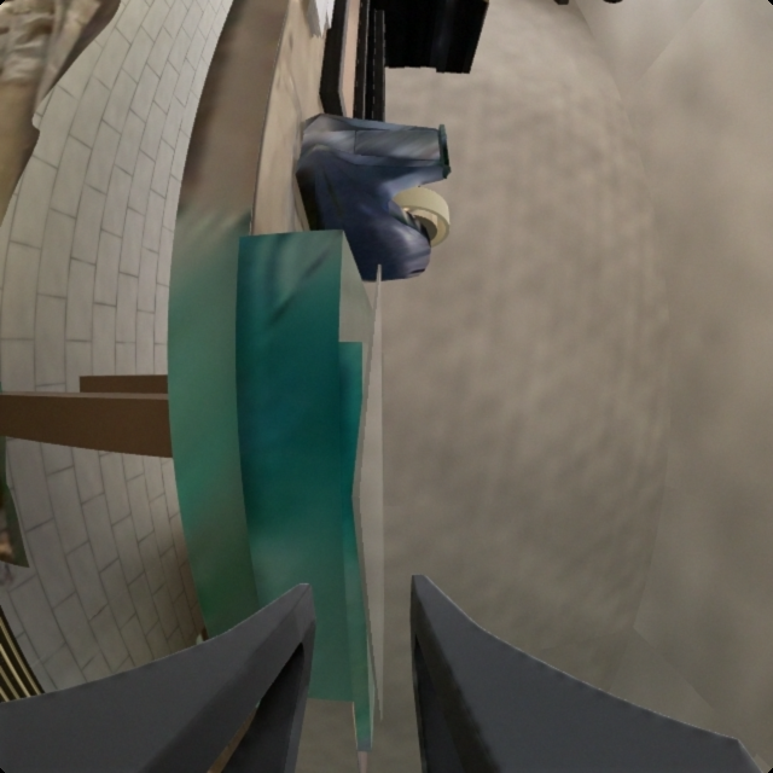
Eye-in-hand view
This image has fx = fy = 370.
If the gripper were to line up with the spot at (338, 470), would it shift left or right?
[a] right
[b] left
[b] left
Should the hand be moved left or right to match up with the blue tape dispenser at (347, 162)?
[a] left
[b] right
[a] left
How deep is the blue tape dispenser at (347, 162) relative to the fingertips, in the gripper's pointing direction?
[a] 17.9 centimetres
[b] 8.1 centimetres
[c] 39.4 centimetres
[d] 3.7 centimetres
[a] 17.9 centimetres
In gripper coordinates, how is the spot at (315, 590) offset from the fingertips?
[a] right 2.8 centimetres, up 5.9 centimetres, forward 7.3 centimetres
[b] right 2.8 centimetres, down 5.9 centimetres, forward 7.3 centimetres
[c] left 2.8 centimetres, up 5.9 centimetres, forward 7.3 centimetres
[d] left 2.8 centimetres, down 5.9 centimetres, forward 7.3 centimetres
[d] left 2.8 centimetres, down 5.9 centimetres, forward 7.3 centimetres
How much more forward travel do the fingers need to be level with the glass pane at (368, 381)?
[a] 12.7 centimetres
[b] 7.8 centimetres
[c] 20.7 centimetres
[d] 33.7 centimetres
[b] 7.8 centimetres
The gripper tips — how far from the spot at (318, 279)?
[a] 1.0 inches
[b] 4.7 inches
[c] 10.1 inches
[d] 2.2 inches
[b] 4.7 inches
